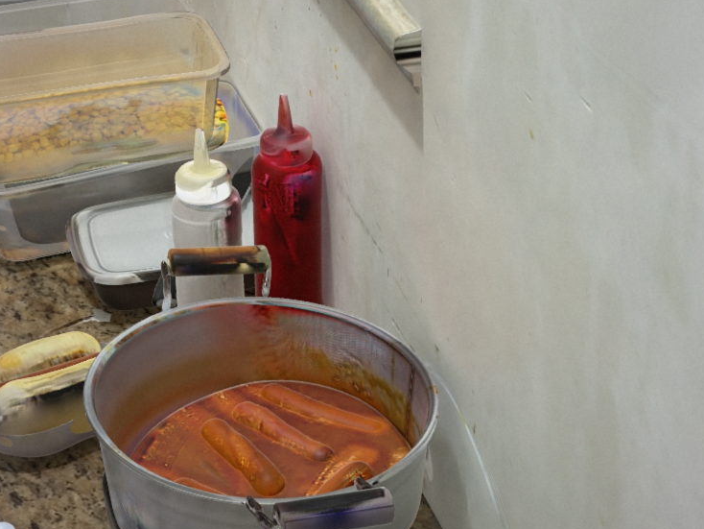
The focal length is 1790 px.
Depth estimate for the sausage near 295,440, please. Tell me briefly. Maybe 139 centimetres.
Checking: how far is the spot at 81,357 from my camera right now? Tell me briefly. Looks like 159 centimetres.
The spot at 142,268 further away than the spot at 347,494? yes
The spot at 206,511 is how far from the camera? Tell me briefly. Estimated at 124 centimetres.
Which object, the spot at 240,515 or the spot at 320,163, has more distance to the camera? Tell me briefly. the spot at 320,163
What is the direct line distance between the spot at 245,211 and the sausage near 295,440? Tell me briefly. About 44 centimetres.
From this vantage point, how far off is the spot at 245,211? Tell me briefly. 179 centimetres from the camera.
